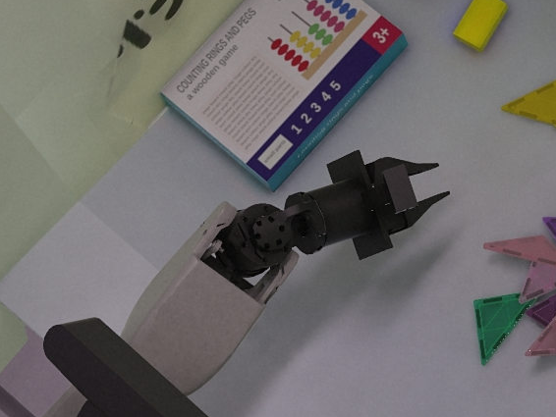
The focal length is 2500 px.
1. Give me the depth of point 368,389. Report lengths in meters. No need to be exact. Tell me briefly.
I'd say 2.6 metres.
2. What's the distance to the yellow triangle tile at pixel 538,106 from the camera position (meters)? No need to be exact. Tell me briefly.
Approximately 2.7 metres.
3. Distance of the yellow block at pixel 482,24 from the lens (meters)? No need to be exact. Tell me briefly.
Maybe 2.7 metres.
